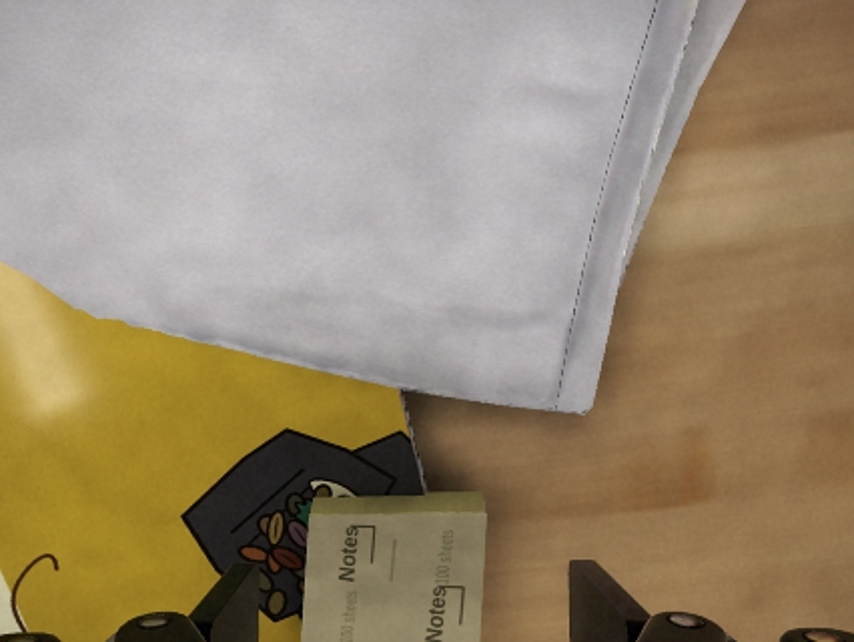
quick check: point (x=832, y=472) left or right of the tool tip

Point (x=832, y=472) lies to the gripper's right.

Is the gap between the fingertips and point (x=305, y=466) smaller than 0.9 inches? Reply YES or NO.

NO

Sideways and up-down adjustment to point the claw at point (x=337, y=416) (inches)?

Before approaching point (x=337, y=416), the arm must first move 0.8 inches left and 1.6 inches up.

